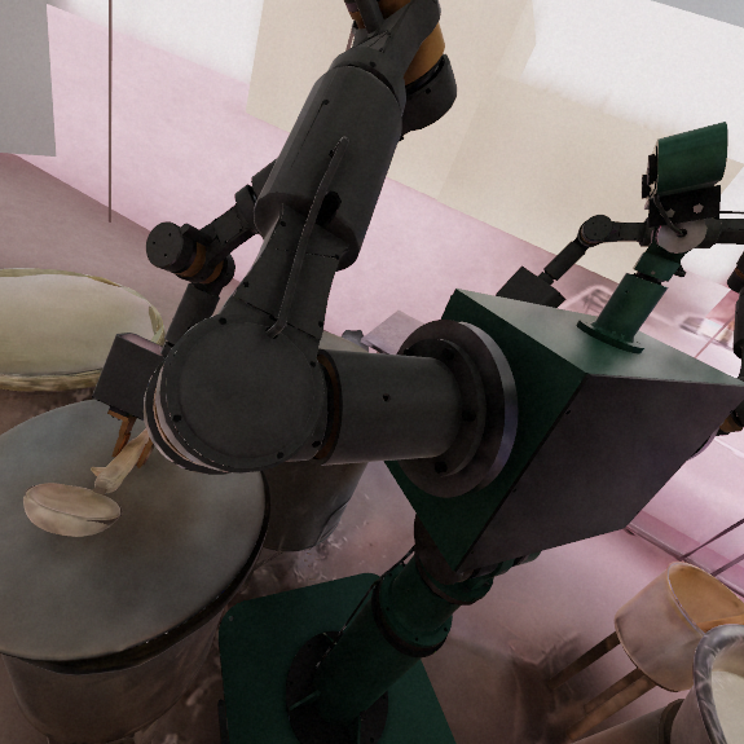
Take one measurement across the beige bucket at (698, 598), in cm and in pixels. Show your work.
True size ≈ 33.5 cm
Opposite edges: (639, 668), (712, 577)
Size in the image = sqrt((712 - 639)^2 + (668 - 577)^2) = 117 px
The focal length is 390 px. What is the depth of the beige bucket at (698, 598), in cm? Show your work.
Distance from the camera = focal length * true size / size in the image = 390 * 33.5 / 117 = 111.7 cm
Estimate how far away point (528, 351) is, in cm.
33.1
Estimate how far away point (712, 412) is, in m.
0.427
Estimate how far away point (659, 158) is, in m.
0.312
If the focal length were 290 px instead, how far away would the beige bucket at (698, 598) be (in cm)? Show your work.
Distance from the camera = focal length * true size / size in the image = 290 * 33.5 / 117 = 83.0 cm
